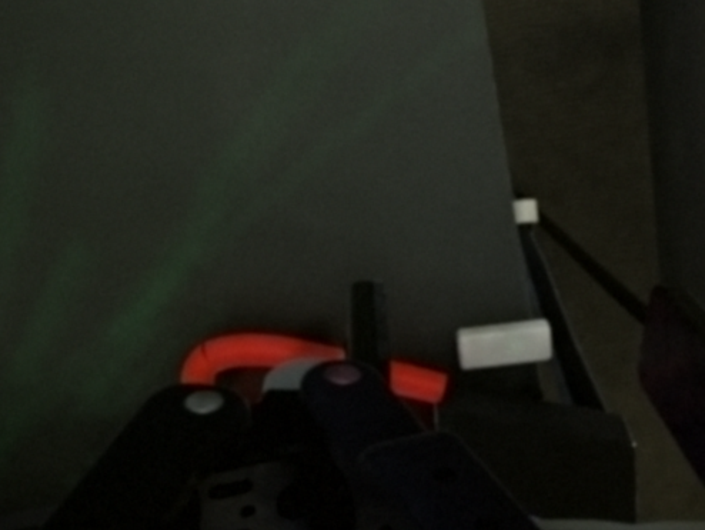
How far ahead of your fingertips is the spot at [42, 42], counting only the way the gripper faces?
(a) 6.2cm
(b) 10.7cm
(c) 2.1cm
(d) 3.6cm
d
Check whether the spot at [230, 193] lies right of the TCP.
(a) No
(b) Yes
a
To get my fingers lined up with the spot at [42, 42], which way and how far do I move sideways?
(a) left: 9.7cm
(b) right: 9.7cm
a
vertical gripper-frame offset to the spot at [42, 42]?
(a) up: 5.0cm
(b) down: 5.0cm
a
